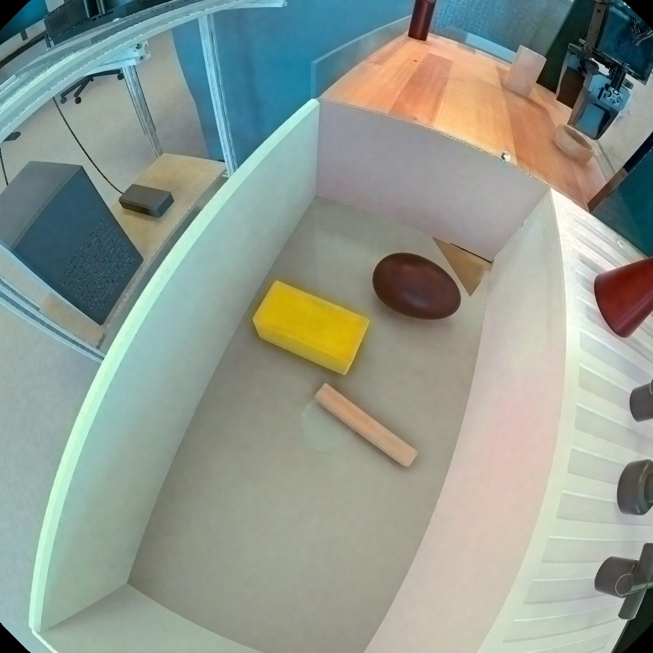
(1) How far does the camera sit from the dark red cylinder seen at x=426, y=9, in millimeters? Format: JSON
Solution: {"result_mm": 220}
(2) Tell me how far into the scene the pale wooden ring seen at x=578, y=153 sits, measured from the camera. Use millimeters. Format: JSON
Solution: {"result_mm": 162}
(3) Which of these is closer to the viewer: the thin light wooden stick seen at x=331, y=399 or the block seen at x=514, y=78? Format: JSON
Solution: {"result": "thin light wooden stick"}
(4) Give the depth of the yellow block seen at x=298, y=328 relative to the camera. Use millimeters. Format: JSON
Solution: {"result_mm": 165}
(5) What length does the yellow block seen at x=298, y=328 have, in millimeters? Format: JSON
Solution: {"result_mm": 60}
